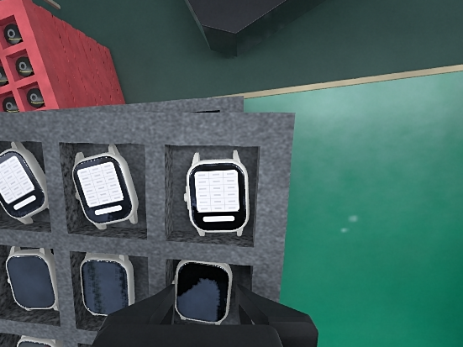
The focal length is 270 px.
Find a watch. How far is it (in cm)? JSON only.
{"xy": [223, 180], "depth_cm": 16.9}
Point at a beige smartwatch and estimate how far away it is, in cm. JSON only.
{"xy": [21, 190], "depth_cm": 19.1}
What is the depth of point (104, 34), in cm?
95.3
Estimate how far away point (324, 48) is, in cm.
86.5
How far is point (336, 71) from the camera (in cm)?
87.4
